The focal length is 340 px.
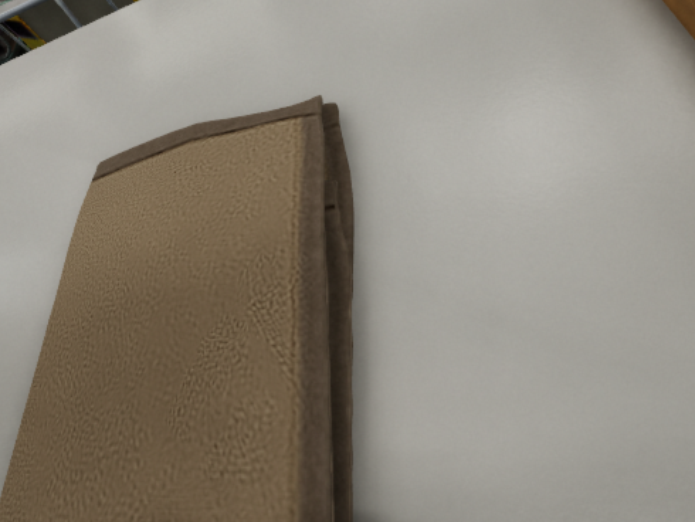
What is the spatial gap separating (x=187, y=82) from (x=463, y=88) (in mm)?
183

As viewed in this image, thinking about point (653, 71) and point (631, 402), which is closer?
point (631, 402)

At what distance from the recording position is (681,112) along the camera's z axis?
0.157m

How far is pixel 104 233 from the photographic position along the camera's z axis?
0.592 feet

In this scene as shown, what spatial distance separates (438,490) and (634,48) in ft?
0.678

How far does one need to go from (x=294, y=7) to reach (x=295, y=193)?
170mm

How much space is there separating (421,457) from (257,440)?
6.0 cm

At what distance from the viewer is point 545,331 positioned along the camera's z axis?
131 millimetres

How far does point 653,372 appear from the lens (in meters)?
0.120

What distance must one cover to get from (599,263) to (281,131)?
14.8cm

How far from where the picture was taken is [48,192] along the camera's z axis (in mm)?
232

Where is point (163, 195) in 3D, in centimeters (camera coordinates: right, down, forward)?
(-9.7, -3.4, 17.5)

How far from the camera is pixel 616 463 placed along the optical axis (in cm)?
11.1

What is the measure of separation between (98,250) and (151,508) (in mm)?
132

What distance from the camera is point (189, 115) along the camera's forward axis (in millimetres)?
229

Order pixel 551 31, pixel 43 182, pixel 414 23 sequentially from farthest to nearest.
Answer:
1. pixel 43 182
2. pixel 414 23
3. pixel 551 31

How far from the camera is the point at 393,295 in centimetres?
14.9

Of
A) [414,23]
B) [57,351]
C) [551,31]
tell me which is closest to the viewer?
[57,351]

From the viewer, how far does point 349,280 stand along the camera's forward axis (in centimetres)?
14.7

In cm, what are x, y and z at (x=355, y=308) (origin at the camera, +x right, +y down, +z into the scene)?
(0.2, 2.2, 15.0)

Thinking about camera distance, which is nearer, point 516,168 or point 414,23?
point 516,168

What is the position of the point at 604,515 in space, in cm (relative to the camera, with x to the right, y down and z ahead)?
(7.8, 7.9, 10.6)

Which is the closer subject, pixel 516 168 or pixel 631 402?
pixel 631 402
